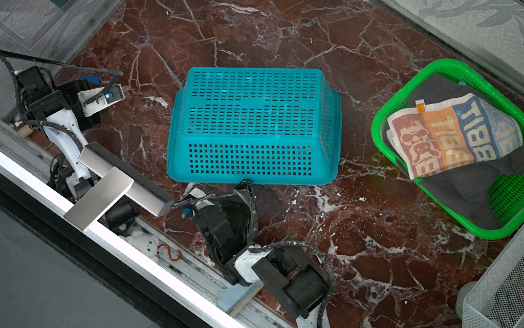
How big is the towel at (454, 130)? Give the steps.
Real size: about 25.4 cm
Edge pixels: (392, 146), (510, 116)
Size in pixels = sqrt((510 - 392)^2 + (146 - 116)^2) = 122 px
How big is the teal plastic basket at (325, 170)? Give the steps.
Real size: about 36.1 cm
Edge pixels: (170, 124), (341, 127)
Size in pixels = sqrt((341 - 170)^2 + (127 - 124)^2) = 171 px
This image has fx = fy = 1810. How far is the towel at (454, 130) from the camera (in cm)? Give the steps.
Depth = focal length * real size / size in pixels = 1810 * 25.4 / 122 = 376.8 cm
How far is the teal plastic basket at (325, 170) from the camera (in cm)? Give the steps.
Depth = focal length * real size / size in pixels = 1810 * 36.1 / 171 = 382.1 cm
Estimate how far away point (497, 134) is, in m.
3.73
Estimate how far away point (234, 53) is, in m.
3.93
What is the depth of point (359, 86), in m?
3.89
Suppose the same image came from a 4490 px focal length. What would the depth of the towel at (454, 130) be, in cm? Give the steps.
Depth = focal length * real size / size in pixels = 4490 * 25.4 / 122 = 934.8 cm
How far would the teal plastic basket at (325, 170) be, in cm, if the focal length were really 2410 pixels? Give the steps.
Depth = focal length * real size / size in pixels = 2410 * 36.1 / 171 = 508.8 cm
